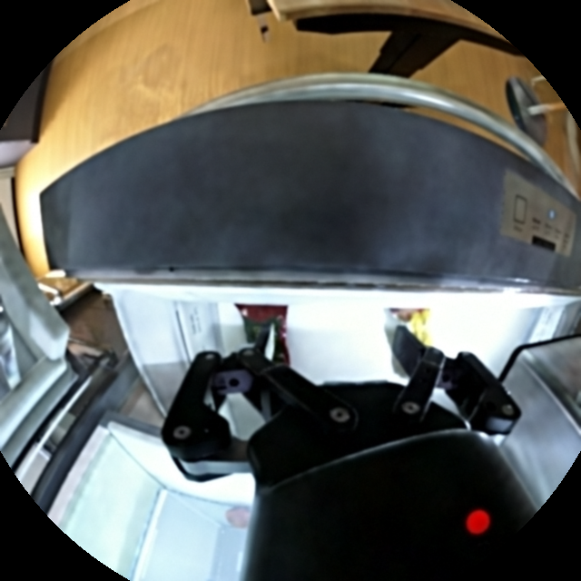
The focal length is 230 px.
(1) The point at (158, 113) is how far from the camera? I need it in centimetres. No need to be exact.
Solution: 71cm.
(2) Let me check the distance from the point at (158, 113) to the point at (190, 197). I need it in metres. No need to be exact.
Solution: 1.13m.
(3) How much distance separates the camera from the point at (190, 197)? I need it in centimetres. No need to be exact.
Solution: 11cm.
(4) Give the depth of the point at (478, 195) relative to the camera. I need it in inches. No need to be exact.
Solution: 4in.
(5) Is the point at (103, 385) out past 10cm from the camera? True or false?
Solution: True.
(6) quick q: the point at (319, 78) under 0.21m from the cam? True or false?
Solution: True.
